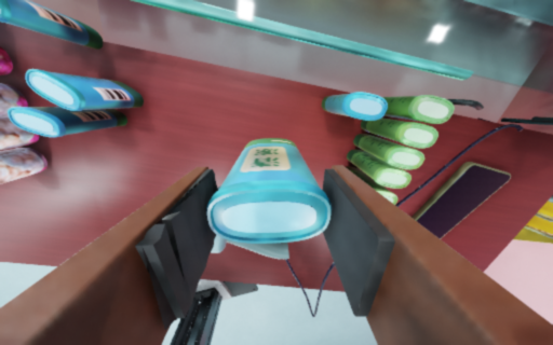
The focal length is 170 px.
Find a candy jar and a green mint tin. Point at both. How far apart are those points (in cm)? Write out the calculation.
Candy jar: pixel (28, 165), depth ≈ 21.9 cm
Green mint tin: pixel (408, 133), depth ≈ 15.9 cm
Difference in the image plane ≈ 45.6 cm
Depth difference = 21.9 - 15.9 = 6.0 cm
Total distance = √(difference in the image plane² + depth difference²) = √(45.6² + 6.0²) = 46.0 cm
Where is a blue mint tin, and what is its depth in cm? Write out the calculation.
Location: (254, 187)
Edges: (218, 190), (322, 190)
Size in the image = 322 - 218 = 104 px
True size ≈ 3.3 cm
Distance from the camera = focal length · true size / size in the image = 170 · 3.3 / 104 = 5.4 cm
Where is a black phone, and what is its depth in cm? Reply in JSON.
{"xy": [448, 215], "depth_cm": 28.2}
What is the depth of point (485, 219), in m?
0.302
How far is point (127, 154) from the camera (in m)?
0.240
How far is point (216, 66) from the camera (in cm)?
20.0
